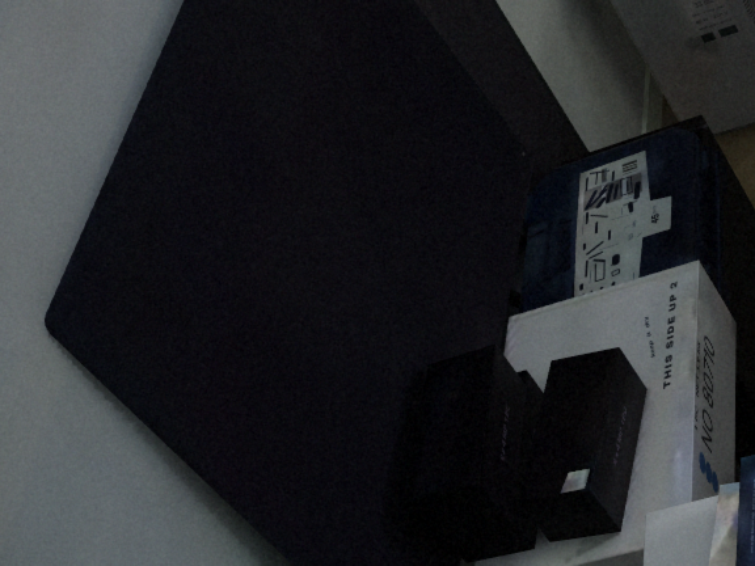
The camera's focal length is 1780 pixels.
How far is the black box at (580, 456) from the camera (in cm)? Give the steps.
Actual size: about 21.9 cm
Edge pixels: (565, 539), (600, 351)
Size in pixels = sqrt((600 - 565)^2 + (539 - 351)^2) = 191 px
Distance = focal length * actual size / size in pixels = 1780 * 21.9 / 191 = 204.1 cm
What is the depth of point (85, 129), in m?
1.674
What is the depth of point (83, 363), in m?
1.560
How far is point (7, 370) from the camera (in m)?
1.477
